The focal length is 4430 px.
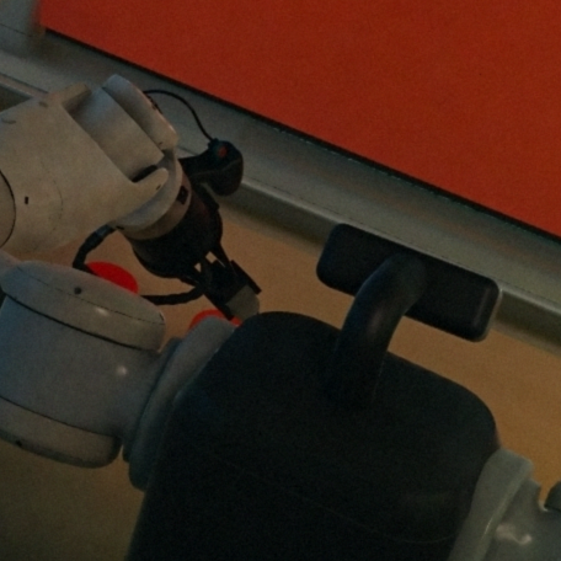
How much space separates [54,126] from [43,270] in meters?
0.456

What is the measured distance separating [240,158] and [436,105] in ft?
1.485

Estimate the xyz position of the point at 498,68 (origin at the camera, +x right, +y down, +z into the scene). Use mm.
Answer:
(199, -194, 4046)

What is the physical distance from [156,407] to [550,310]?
115.1cm

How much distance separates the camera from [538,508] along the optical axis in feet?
9.860

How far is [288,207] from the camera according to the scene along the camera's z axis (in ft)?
13.592

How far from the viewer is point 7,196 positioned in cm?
339.4

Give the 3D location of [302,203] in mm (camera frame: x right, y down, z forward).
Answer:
(20, -72, 4137)

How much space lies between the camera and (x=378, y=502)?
9.577 feet

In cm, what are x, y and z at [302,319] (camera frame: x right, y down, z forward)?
(1.5, 2.7, 304.8)

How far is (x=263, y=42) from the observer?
4114 mm

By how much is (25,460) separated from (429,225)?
555mm

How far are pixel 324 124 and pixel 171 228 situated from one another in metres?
0.531

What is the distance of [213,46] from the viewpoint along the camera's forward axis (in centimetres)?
413.3

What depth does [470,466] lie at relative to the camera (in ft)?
9.718

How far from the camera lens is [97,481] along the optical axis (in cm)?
374.3

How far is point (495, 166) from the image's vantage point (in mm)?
4097
